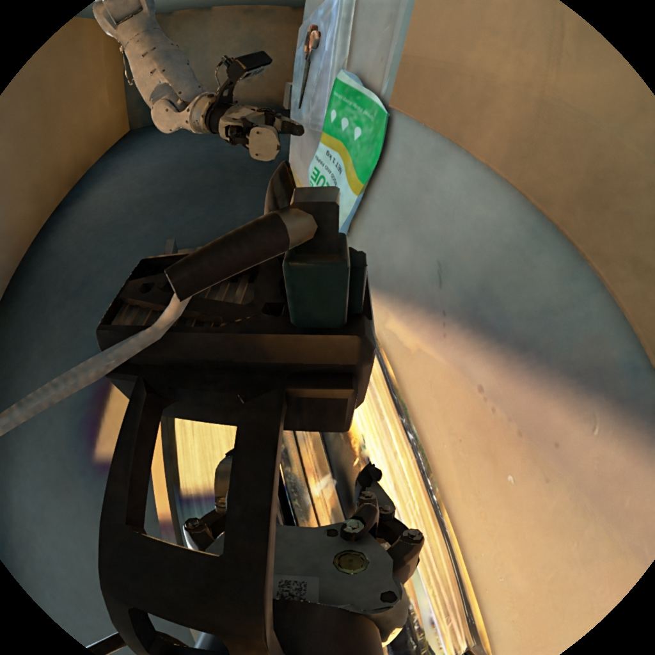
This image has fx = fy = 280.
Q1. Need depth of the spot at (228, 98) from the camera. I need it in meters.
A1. 0.327

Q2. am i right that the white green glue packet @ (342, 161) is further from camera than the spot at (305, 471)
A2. Yep.

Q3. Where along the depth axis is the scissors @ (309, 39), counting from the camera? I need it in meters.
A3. 0.328

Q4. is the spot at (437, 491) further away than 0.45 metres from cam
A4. Nope.

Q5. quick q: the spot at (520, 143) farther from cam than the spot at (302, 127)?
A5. Nope.

